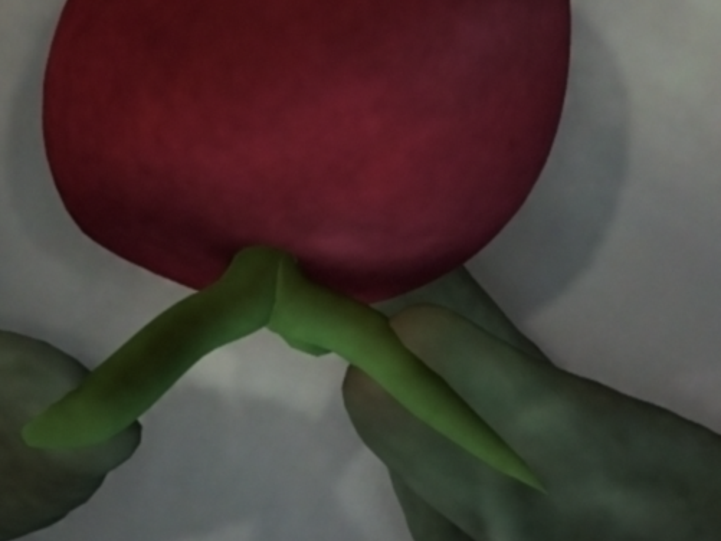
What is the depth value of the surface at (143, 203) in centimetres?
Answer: 15.3
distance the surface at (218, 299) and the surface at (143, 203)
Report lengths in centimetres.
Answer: 1.5
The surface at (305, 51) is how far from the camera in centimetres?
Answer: 13.6
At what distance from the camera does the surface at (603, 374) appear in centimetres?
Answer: 20.9
